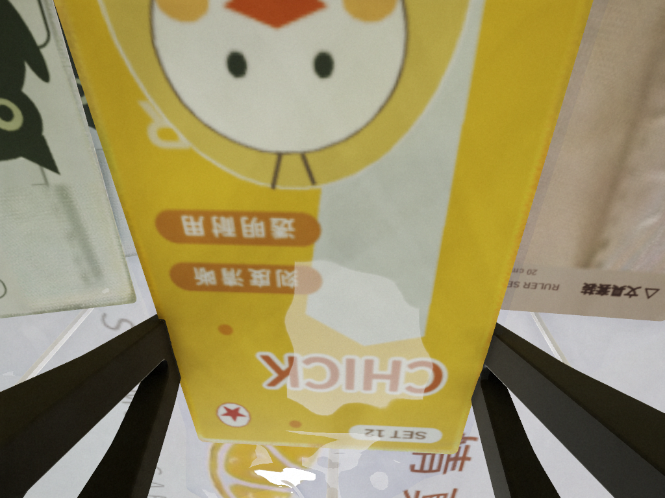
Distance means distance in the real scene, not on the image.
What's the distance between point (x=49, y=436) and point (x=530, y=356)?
3.4 inches
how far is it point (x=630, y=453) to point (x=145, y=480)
3.7 inches
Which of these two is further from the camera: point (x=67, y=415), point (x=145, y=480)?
point (x=145, y=480)
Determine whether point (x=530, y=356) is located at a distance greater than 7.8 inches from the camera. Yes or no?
no
